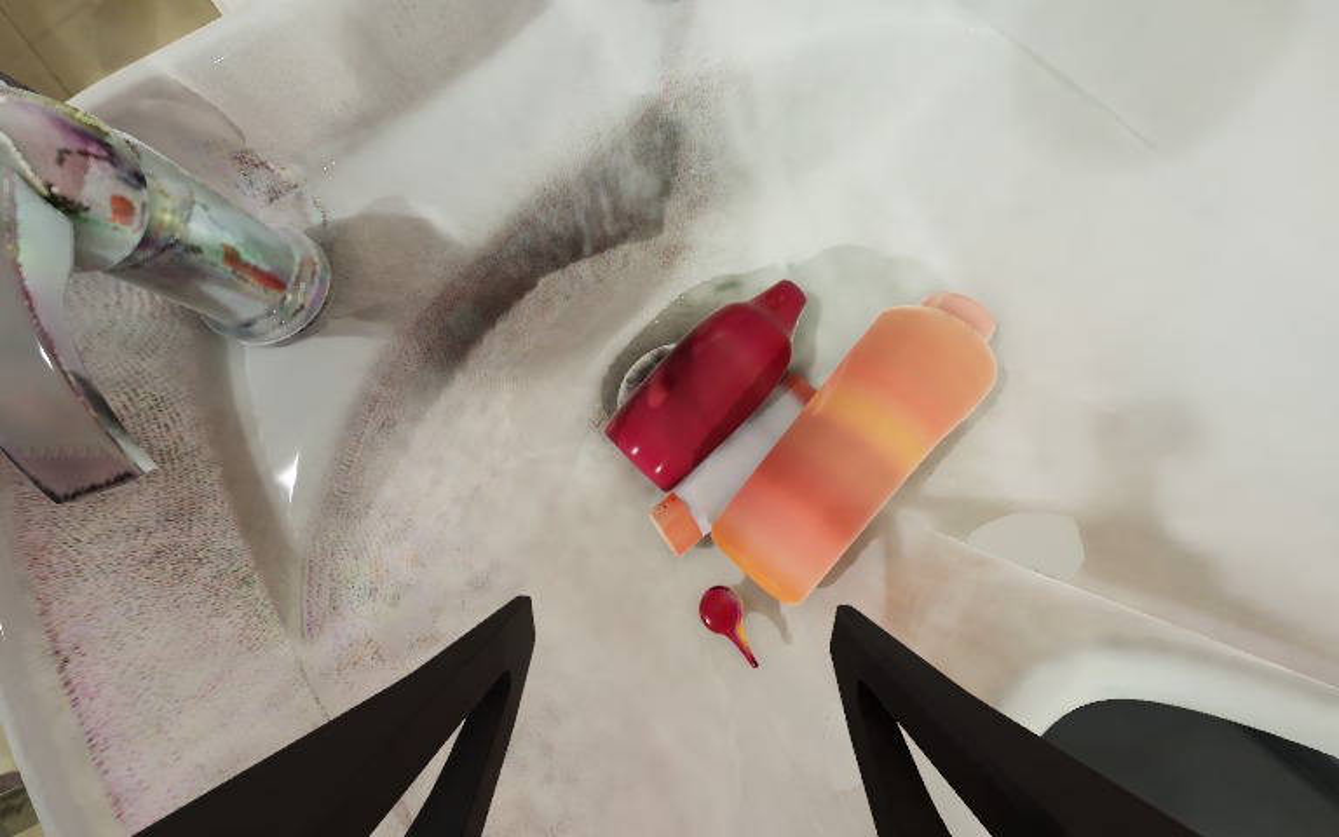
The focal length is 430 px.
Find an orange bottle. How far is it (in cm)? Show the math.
Pixel: (888, 403)
Opposite edges: (741, 569), (978, 303)
Span in the image = sqrt((978 - 741)**2 + (569 - 303)**2) = 356 px
True span ~ 21.2 cm
Distance = focal length * true span / span in the image = 430 * 21.2 / 356 = 25.6 cm
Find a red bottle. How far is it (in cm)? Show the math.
Pixel: (700, 363)
Opposite edges: (632, 461), (801, 292)
Span in the image = sqrt((801 - 632)**2 + (461 - 292)**2) = 239 px
True span ~ 17.7 cm
Distance = focal length * true span / span in the image = 430 * 17.7 / 239 = 31.8 cm
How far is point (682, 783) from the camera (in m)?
0.24
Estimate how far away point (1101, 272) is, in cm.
22.7
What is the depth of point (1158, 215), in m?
0.20
